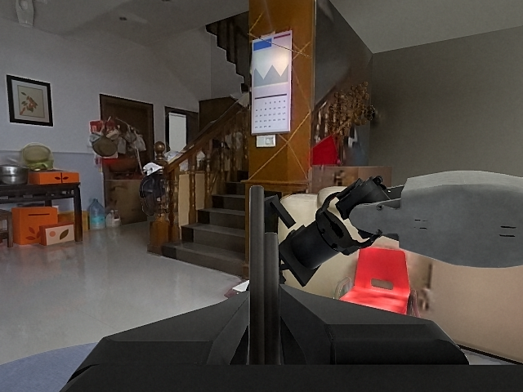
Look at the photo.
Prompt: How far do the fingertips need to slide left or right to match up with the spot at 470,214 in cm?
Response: 20.9 to the right

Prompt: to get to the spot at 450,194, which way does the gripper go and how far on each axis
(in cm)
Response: 19.2 to the right; 1.0 up; 19.6 forward

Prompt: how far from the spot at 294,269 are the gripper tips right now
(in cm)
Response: 31.1

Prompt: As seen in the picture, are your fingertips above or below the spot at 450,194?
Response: below

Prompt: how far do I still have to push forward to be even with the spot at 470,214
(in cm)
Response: 18.8

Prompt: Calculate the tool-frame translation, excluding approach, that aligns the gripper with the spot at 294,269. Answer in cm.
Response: 4.5 to the right; 11.0 down

